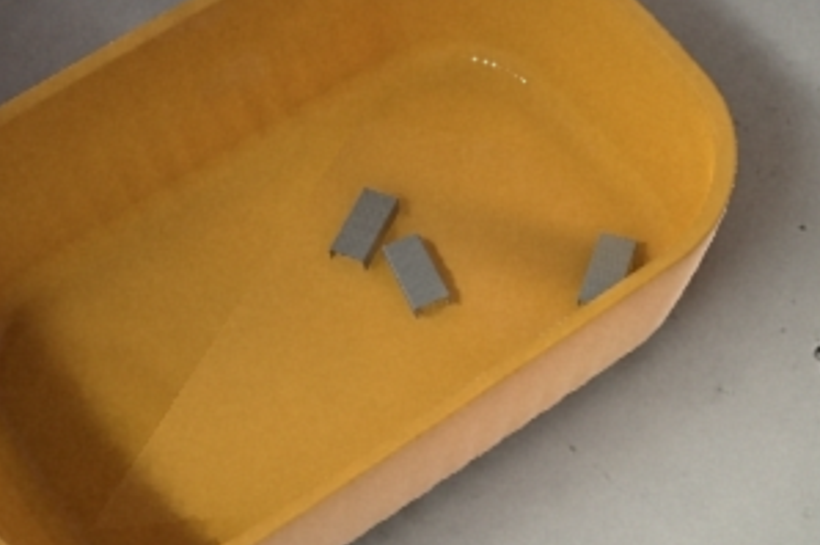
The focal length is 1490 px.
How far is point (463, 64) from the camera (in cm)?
52.1
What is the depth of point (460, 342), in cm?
47.8
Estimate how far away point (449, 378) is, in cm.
47.3
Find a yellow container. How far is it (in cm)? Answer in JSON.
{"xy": [127, 202], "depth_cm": 49.0}
